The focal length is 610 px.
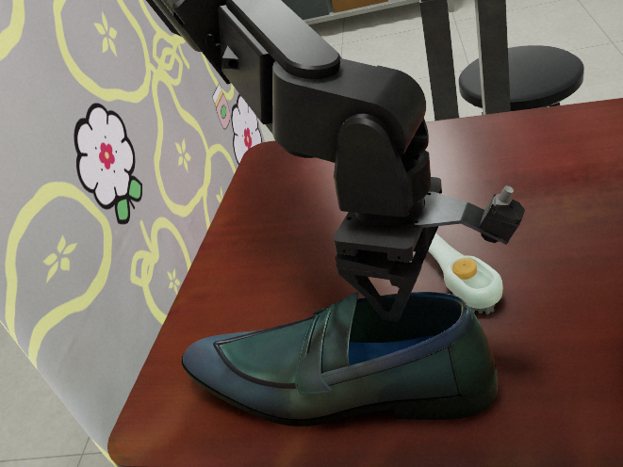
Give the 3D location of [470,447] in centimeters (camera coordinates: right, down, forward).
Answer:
(13.7, 18.4, 52.2)

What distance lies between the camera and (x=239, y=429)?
23.42 inches

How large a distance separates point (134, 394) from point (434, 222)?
1.276ft

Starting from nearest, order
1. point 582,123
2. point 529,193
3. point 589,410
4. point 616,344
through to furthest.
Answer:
point 589,410 < point 616,344 < point 529,193 < point 582,123

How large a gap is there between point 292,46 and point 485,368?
30.8cm

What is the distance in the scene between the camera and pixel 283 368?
1.888 feet

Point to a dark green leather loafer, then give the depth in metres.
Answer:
(330, 378), 0.534 metres

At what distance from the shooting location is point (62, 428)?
1645mm

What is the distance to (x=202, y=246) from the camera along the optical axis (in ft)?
2.790

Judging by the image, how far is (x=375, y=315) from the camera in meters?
0.592

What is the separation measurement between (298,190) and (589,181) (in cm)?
39.4

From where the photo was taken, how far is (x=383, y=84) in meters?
0.443

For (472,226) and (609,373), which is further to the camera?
(609,373)

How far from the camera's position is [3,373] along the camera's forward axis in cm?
187.6

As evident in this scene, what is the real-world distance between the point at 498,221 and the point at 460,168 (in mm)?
405

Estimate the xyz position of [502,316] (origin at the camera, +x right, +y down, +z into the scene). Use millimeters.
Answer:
(197, 86, 626)

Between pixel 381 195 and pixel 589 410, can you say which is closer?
pixel 381 195

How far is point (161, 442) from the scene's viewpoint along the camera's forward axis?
605 mm
